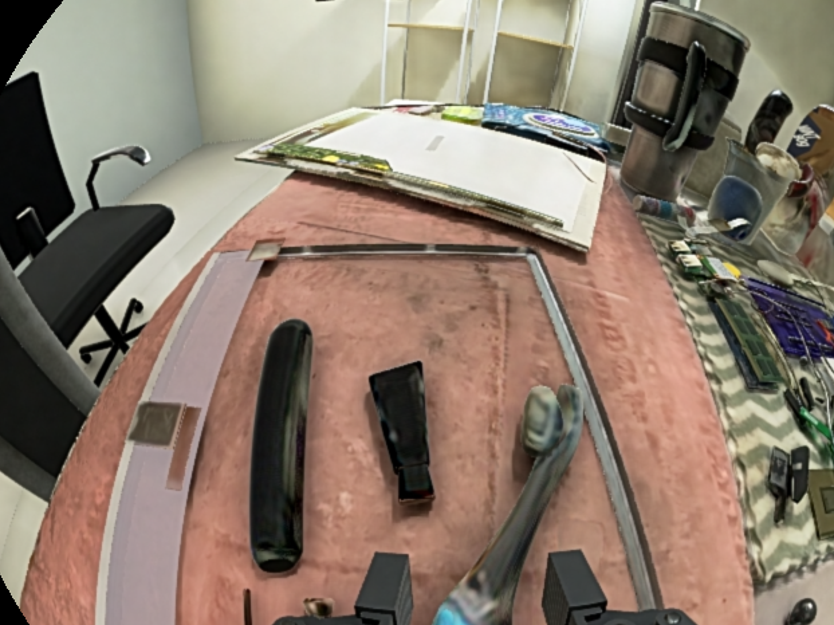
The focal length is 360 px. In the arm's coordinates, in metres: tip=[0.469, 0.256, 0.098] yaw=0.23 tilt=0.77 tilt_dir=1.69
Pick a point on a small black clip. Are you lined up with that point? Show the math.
Small black clip: pixel (782, 470)
Where the gripper would land if it went straight down: (472, 588)
Gap right in the image ≈ 0.150 m
Gap up in the image ≈ 0.027 m
Image right, in the arm's axes = (cos(yaw), sin(yaw)) = (cos(0.23), sin(0.23)) = (0.974, 0.228)
Image up, in the arm's axes = (-sin(yaw), cos(yaw)) = (-0.228, 0.974)
Move = gap right × image right + gap up × image up = 0.150 × (0.974, 0.228) + 0.027 × (-0.228, 0.974) = (0.140, 0.060) m
Goal = tip + move = (0.469, 0.256) + (0.140, 0.060) = (0.609, 0.316) m
Length of the move = √(0.140² + 0.060²) = 0.152 m
Lined up (within 0.02 m)? 0.152 ≥ 0.02, so no
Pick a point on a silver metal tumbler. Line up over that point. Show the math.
Silver metal tumbler: pixel (668, 83)
Where the gripper would land if it went straight down: (472, 588)
Gap right in the image ≈ 0.171 m
Gap up in the image ≈ 0.321 m
Image right, in the arm's axes = (cos(yaw), sin(yaw)) = (cos(0.23), sin(0.23)) = (0.974, 0.228)
Image up, in the arm's axes = (-sin(yaw), cos(yaw)) = (-0.228, 0.974)
Move = gap right × image right + gap up × image up = 0.171 × (0.974, 0.228) + 0.321 × (-0.228, 0.974) = (0.093, 0.352) m
Goal = tip + move = (0.469, 0.256) + (0.093, 0.352) = (0.562, 0.608) m
Length of the move = √(0.093² + 0.352²) = 0.364 m
Lined up already (within 0.02 m)? 0.364 ≥ 0.02, so no
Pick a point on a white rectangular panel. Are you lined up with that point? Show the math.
White rectangular panel: pixel (453, 166)
Where the gripper would land if it went straight down: (472, 588)
Gap right in the image ≈ -0.011 m
Gap up in the image ≈ 0.274 m
Image right, in the arm's axes = (cos(yaw), sin(yaw)) = (cos(0.23), sin(0.23)) = (0.974, 0.228)
Image up, in the arm's axes = (-sin(yaw), cos(yaw)) = (-0.228, 0.974)
Move = gap right × image right + gap up × image up = -0.011 × (0.974, 0.228) + 0.274 × (-0.228, 0.974) = (-0.073, 0.264) m
Goal = tip + move = (0.469, 0.256) + (-0.073, 0.264) = (0.396, 0.520) m
Length of the move = √((-0.073)² + 0.264²) = 0.274 m
Lined up (within 0.02 m)? 0.274 ≥ 0.02, so no
